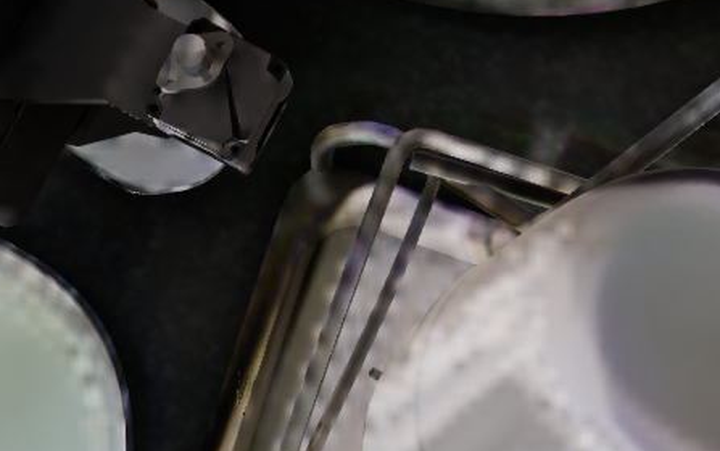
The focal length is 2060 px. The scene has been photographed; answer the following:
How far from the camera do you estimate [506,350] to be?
1.535 ft

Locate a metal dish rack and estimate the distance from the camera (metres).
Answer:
(414, 145), 0.561 metres

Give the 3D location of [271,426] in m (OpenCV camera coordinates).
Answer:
(-0.025, 0.058, 0.590)

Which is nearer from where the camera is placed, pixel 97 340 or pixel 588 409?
pixel 588 409

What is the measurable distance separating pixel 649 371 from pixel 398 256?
11.5cm

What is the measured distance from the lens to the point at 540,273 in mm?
469

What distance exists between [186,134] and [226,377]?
0.13 m

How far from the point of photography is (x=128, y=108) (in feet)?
1.59

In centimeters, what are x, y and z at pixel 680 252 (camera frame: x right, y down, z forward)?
(7.3, 0.6, 47.3)

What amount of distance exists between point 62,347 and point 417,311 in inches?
4.12

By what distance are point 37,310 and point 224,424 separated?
6.6 cm

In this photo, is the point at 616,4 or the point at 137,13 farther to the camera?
the point at 616,4

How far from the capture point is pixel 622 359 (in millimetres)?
458

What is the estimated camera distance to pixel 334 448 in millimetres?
590

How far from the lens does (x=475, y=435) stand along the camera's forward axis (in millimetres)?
479

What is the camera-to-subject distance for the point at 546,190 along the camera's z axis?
1.835ft

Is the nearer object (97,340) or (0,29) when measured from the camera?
(0,29)

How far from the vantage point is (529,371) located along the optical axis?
460 mm
